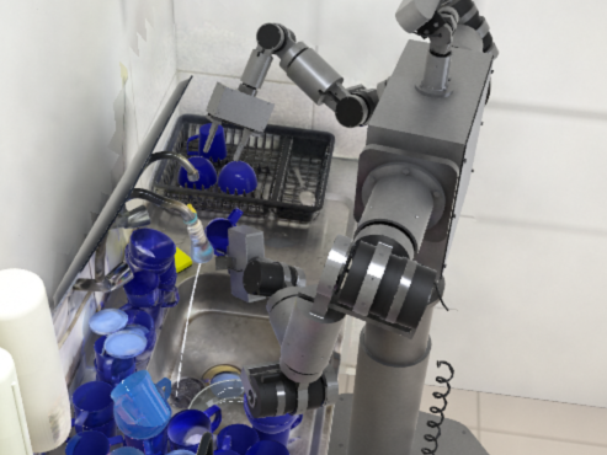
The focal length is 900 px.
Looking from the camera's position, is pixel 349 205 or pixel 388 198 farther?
pixel 349 205

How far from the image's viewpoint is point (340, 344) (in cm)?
199.5

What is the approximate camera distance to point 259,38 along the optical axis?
6.793 ft

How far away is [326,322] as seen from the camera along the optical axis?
4.464 feet

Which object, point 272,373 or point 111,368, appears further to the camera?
point 111,368

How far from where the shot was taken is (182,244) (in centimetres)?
225.3

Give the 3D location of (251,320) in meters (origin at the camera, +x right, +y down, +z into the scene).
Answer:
(-0.127, 0.229, 2.212)

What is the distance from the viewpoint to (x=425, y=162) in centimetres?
143.3

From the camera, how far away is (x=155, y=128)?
167.3cm

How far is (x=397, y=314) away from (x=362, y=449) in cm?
93.5

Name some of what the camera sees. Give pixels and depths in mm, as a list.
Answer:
- black dish rack (319, 140): 2487 mm
- blue mug (147, 290): 2023 mm

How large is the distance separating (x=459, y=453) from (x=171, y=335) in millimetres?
873

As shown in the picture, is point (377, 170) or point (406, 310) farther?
point (377, 170)

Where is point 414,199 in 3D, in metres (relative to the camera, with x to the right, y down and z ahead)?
(0.174, -0.043, 1.409)

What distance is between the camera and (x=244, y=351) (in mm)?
2134

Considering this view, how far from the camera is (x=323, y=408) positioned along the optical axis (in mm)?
1857

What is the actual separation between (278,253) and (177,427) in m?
0.643

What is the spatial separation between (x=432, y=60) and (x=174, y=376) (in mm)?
976
